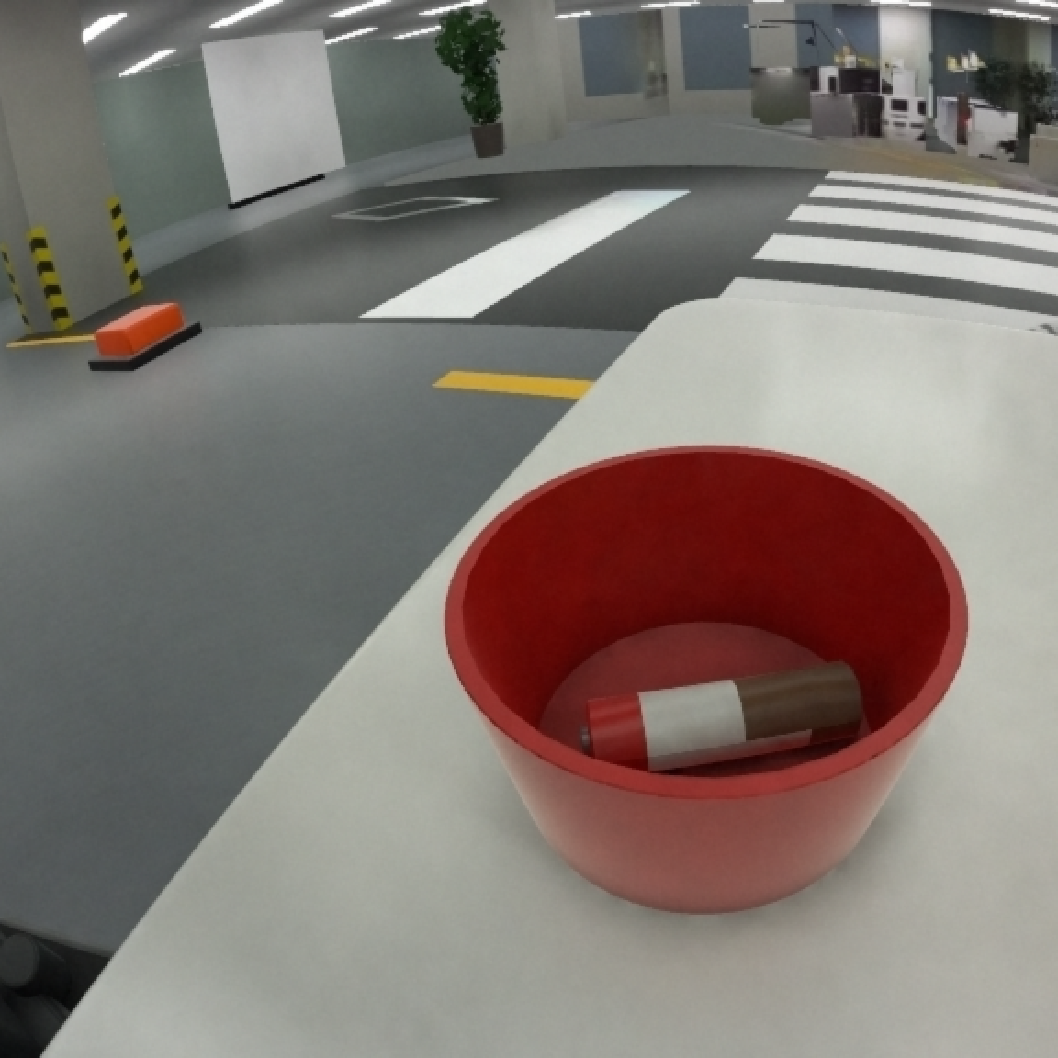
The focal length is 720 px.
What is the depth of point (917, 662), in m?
0.107
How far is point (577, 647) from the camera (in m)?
0.147
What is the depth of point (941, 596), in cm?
10.0
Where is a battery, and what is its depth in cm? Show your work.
Location: (779, 722)
Edges: (581, 742), (861, 698)
Size in the image = √((861 − 581)² + (742 − 698)²) = 283 px
Real size ≈ 5.0 cm
Distance = focal length × real size ÷ size in the image = 720 × 5.0 ÷ 283 = 12.7 cm
